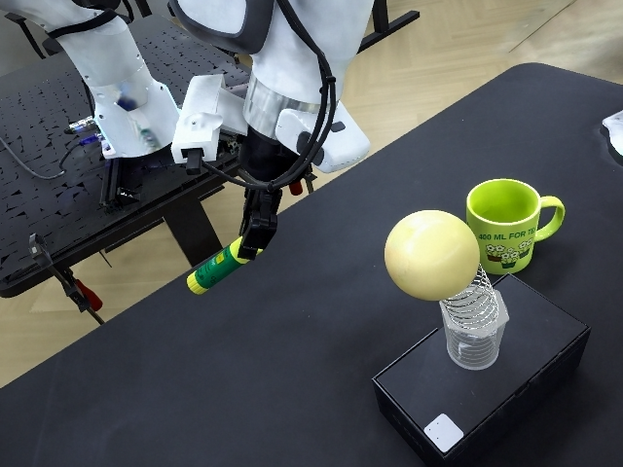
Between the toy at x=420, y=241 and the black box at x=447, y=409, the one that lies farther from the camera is the black box.
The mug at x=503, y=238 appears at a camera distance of 57 cm.
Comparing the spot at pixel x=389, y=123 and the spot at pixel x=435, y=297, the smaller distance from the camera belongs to the spot at pixel x=435, y=297.
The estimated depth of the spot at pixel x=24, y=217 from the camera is 90 cm.
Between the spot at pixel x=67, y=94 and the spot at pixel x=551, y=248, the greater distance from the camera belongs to the spot at pixel x=67, y=94.
